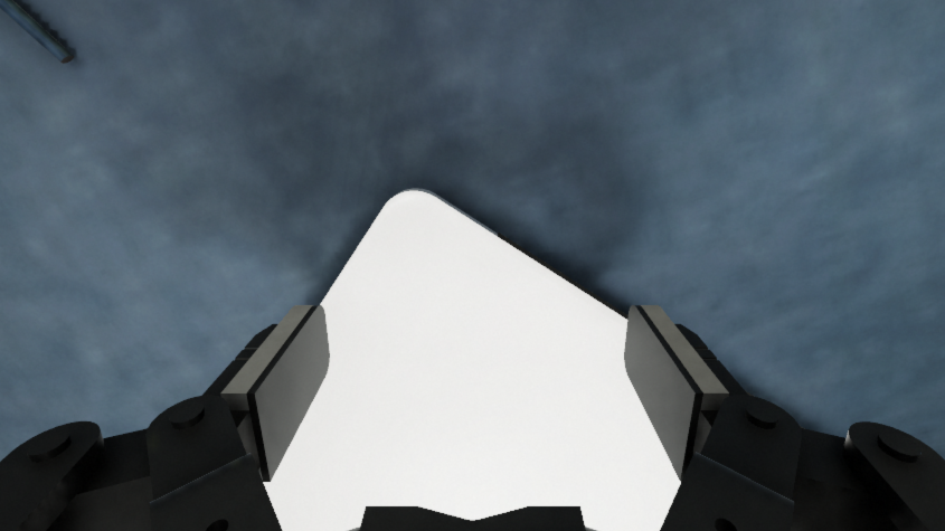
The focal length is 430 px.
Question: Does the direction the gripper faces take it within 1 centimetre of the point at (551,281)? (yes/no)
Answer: no

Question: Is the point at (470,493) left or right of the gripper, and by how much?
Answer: 0.3 centimetres to the left

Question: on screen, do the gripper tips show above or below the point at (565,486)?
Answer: above

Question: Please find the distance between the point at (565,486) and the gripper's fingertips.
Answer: 8.5 centimetres

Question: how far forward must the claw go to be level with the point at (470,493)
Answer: 1.2 centimetres

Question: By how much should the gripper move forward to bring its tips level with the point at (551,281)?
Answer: 0.8 centimetres

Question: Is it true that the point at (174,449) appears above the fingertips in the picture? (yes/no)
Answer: no

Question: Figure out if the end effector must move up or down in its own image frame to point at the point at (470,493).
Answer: down

